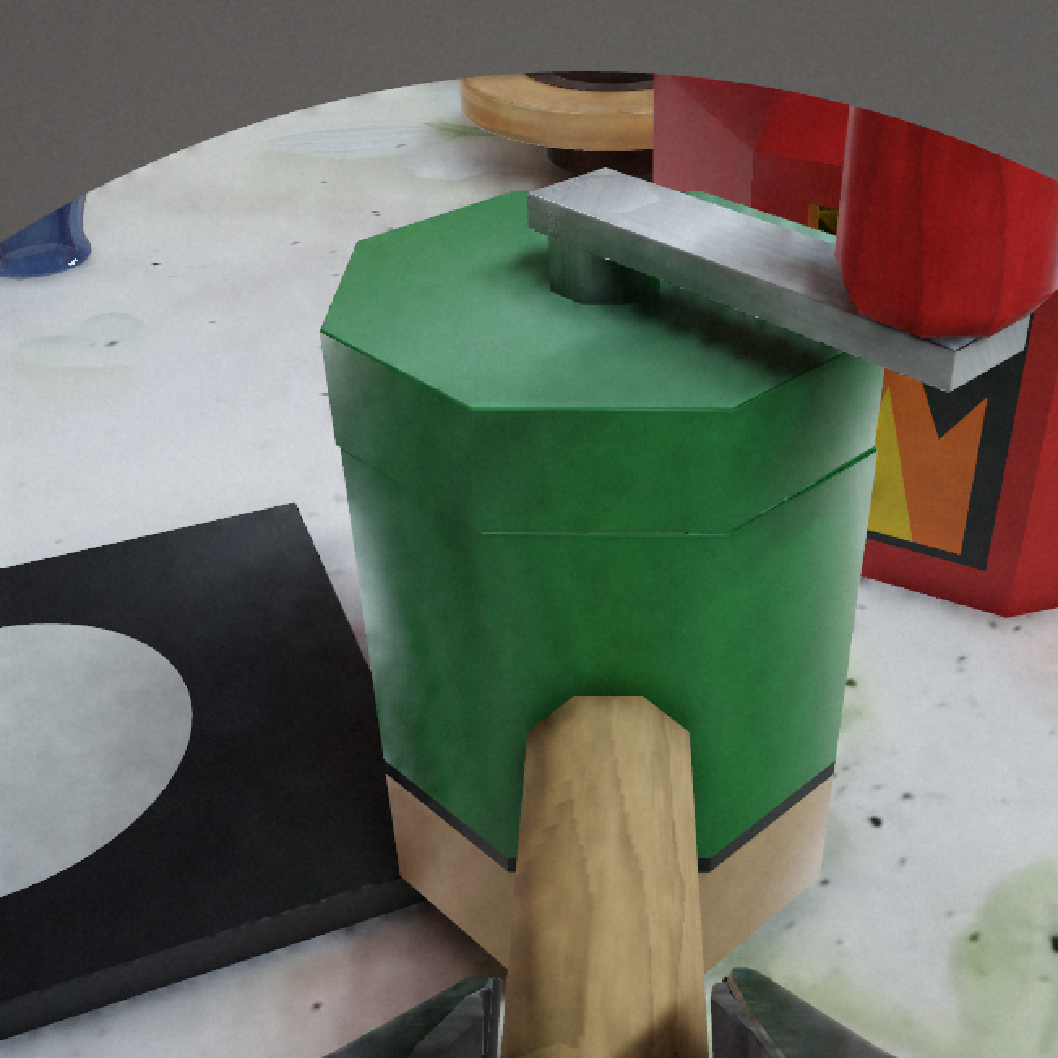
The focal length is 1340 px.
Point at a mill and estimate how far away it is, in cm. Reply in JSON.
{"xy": [542, 719], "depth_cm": 14.8}
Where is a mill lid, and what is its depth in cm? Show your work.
Location: (492, 322)
Edge pixels: (673, 190), (755, 515)
Apparent size = √((755 − 673)² + (515 − 190)²) = 335 px
Actual size ≈ 3.6 cm
Distance from the camera = focal length × actual size ÷ apparent size = 1340 × 3.6 ÷ 335 = 14.4 cm
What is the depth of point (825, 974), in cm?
18.3
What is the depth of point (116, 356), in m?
0.337
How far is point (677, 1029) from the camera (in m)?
0.114
